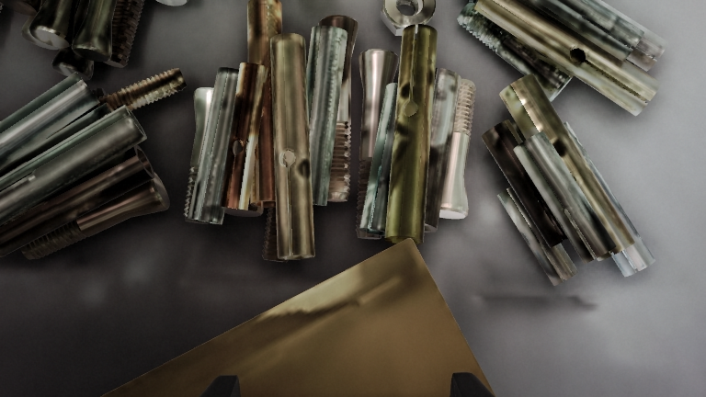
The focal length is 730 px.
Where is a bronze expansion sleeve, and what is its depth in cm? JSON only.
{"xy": [299, 218], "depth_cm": 18.3}
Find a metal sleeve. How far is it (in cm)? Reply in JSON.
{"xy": [548, 178], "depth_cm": 18.5}
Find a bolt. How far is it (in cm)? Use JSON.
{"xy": [83, 45], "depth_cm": 19.6}
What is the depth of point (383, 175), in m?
0.19
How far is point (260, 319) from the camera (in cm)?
14.8
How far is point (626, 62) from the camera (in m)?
0.20
